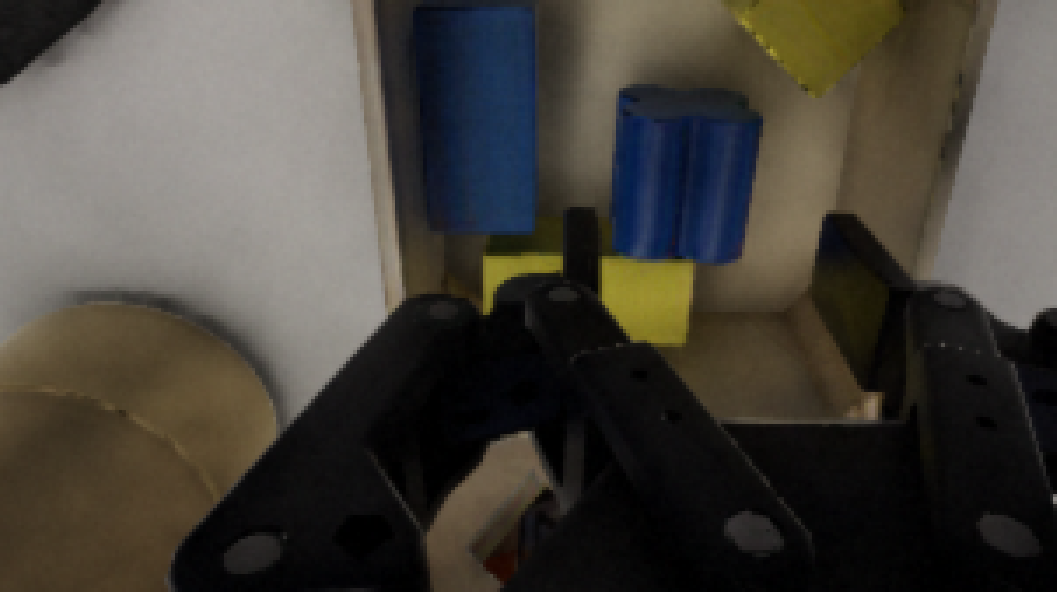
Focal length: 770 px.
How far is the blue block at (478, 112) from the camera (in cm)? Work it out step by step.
Actual span ≈ 3.0 cm
Edge pixels: (420, 112), (538, 112)
Span in pixels = 538 - 420 = 118 px
Distance from the camera = focal length * actual span / span in pixels = 770 * 3.0 / 118 = 19.6 cm
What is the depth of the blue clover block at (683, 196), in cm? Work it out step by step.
Actual span ≈ 4.4 cm
Edge pixels: (680, 254), (691, 91)
Span in pixels = sqrt((691 - 680)^2 + (254 - 91)^2) = 163 px
Distance from the camera = focal length * actual span / span in pixels = 770 * 4.4 / 163 = 20.8 cm
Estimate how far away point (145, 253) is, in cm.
24.5
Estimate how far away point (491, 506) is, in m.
0.252
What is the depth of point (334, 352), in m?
0.264
